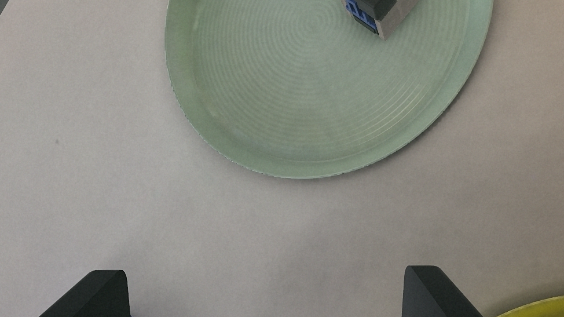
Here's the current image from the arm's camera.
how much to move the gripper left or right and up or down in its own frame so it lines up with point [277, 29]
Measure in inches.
Go 0.1 inches left and 3.3 inches up.
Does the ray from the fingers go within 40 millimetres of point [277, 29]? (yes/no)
No
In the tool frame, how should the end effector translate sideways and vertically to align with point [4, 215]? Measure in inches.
The gripper should go 8.7 inches left and 1.9 inches down.
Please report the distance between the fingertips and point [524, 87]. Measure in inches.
7.3 inches away.
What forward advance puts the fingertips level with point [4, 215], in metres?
0.230 metres or so.
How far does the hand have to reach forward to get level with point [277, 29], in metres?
Roughly 0.185 metres ahead of the tips.
